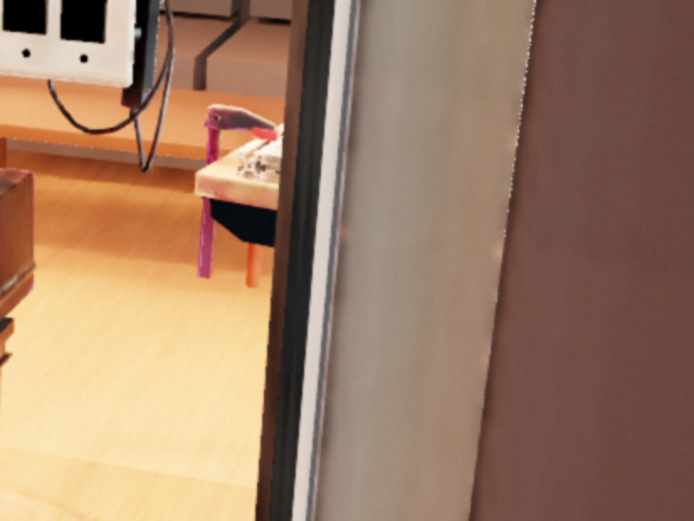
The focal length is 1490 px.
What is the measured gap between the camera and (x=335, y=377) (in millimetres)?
1085

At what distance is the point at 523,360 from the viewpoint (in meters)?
1.07

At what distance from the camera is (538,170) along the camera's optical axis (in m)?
1.03

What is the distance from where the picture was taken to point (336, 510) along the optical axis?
3.675 feet

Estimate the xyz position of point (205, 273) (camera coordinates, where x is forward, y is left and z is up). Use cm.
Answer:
(210.4, 20.0, -1.8)

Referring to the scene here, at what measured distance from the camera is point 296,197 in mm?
942

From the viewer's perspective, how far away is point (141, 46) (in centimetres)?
124.8

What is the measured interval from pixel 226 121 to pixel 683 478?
3.530 ft

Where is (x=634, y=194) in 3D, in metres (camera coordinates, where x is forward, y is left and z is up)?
(1.025, -0.189, 0.045)

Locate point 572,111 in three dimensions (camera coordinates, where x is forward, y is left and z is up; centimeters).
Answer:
(101.2, -14.7, 9.9)

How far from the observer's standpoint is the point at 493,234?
3.396 ft

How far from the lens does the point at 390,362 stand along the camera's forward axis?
1.08m

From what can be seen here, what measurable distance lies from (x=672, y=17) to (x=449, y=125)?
0.16m

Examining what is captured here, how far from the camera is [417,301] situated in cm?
105.8
